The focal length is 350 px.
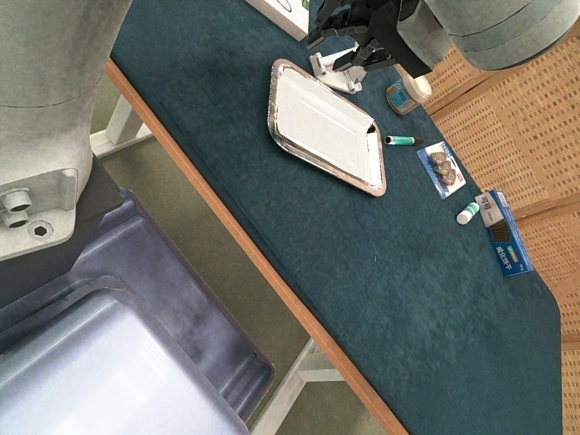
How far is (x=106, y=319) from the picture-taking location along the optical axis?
0.884 ft

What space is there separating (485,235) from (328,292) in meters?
0.59

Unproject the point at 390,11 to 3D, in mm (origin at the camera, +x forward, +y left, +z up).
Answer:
(359, -104, 213)

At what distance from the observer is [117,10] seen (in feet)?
0.51

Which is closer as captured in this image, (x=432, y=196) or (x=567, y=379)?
(x=432, y=196)

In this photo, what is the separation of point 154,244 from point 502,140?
1196 millimetres

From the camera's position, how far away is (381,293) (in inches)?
20.94

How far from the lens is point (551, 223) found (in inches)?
47.63

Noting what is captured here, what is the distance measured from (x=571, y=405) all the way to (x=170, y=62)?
1.67 meters

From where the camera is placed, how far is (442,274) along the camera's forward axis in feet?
2.18

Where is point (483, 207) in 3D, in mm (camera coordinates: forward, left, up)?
(886, -495, 26)

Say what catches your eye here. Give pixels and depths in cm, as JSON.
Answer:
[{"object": "blue cookie box", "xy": [508, 240], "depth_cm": 83.7}, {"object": "brown jar", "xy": [399, 104], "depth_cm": 77.8}]

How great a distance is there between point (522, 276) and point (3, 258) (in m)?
1.06

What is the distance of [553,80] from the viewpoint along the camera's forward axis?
1.09 m

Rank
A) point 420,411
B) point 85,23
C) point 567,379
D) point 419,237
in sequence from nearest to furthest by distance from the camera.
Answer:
point 85,23 < point 420,411 < point 419,237 < point 567,379

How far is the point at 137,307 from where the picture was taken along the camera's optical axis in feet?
0.95

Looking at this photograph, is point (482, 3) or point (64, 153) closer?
point (64, 153)

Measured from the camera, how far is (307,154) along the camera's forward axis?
0.54 m
